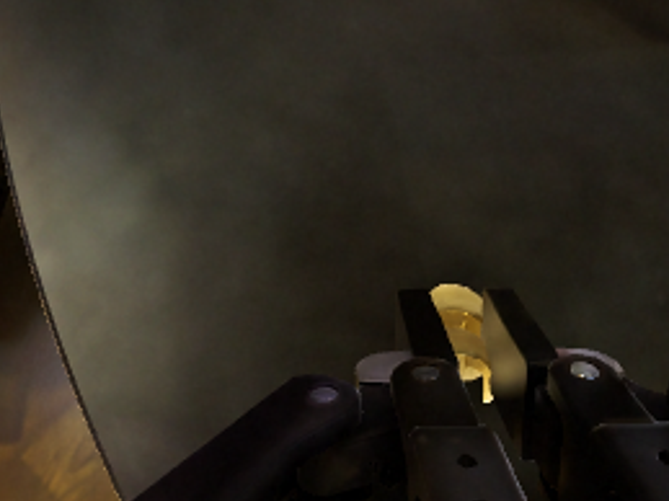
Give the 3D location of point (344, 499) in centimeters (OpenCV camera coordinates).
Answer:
(0.2, 4.1, 12.1)

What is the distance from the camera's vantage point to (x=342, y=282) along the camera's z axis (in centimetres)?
21.5

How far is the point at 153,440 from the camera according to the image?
0.650 feet

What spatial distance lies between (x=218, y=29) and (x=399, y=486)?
166 millimetres

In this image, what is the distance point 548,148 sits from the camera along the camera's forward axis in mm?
234

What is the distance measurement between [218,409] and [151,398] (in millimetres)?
19

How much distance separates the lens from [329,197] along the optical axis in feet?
0.728

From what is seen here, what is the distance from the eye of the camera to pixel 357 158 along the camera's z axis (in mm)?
226

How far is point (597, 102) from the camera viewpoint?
24.1cm

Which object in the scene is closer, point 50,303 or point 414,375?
point 414,375

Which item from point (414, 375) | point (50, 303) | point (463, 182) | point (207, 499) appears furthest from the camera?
point (463, 182)

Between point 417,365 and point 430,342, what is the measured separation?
1.6cm

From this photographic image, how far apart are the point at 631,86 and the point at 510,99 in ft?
0.146

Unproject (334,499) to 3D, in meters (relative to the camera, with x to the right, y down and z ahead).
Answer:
(0.000, 0.041, 0.121)

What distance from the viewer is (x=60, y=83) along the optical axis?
0.222m

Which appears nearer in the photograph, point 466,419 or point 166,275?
point 466,419

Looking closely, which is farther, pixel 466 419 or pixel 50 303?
pixel 50 303

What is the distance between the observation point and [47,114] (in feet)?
0.719

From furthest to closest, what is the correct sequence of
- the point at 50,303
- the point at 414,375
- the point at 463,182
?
1. the point at 463,182
2. the point at 50,303
3. the point at 414,375

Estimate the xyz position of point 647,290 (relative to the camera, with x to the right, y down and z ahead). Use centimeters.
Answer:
(9.8, 1.2, 22.5)

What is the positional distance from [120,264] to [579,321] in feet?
0.458

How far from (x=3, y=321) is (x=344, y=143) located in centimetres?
84.5

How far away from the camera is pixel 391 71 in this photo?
236 millimetres
